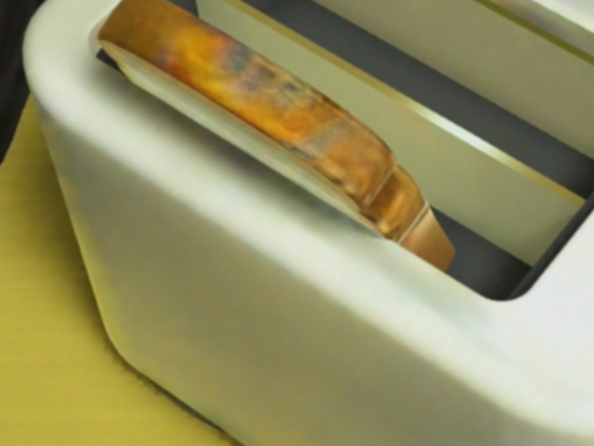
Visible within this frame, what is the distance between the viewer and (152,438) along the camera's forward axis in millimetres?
539

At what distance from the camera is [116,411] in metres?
0.546

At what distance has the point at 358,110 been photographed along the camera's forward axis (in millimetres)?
439

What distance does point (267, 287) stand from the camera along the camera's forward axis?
0.405 m

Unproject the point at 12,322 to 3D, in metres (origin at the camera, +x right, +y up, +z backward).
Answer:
(-0.104, -0.037, -0.570)

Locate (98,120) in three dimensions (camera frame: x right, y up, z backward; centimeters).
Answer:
(-5.3, 2.7, -41.2)

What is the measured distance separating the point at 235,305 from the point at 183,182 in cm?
4.7

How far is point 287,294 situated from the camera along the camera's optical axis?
39.9 cm

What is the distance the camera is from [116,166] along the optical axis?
1.358 feet

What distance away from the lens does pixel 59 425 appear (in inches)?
21.46

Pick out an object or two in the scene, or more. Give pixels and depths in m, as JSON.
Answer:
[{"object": "brown bread slice", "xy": [252, 108], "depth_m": 0.353}]

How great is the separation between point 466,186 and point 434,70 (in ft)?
0.207

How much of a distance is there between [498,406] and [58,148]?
0.499 feet

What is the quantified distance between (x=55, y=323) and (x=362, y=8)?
17.4 cm

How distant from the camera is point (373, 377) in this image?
15.80 inches
